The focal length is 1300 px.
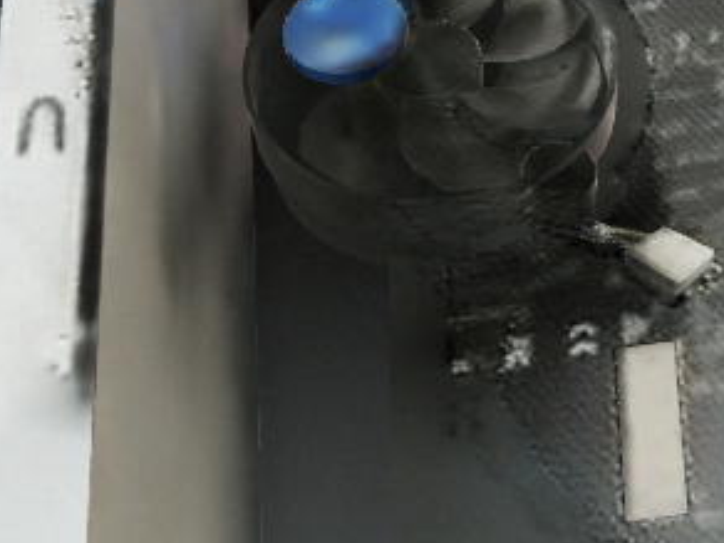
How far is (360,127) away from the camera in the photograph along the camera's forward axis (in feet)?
0.907

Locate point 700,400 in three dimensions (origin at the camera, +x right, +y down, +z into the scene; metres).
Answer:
(0.066, 0.025, 0.255)

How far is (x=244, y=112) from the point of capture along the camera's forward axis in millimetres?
342

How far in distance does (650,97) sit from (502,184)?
0.178ft

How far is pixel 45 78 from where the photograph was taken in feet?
0.630

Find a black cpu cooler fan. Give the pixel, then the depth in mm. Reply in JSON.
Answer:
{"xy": [494, 122], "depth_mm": 282}

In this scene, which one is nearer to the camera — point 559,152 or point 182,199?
point 182,199

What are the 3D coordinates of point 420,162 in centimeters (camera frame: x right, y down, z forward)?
(1.2, -2.2, 26.5)

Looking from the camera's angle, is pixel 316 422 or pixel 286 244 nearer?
pixel 316 422

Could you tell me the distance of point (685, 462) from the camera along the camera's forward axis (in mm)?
249

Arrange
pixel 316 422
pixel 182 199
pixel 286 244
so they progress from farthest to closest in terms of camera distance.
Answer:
1. pixel 286 244
2. pixel 316 422
3. pixel 182 199

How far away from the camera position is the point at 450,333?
268mm

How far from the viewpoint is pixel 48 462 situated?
0.166m

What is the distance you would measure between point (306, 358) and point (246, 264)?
2.8 cm

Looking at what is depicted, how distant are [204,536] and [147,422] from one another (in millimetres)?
46

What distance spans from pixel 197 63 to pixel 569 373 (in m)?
0.100

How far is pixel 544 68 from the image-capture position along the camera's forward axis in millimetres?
289

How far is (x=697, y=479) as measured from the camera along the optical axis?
0.247m
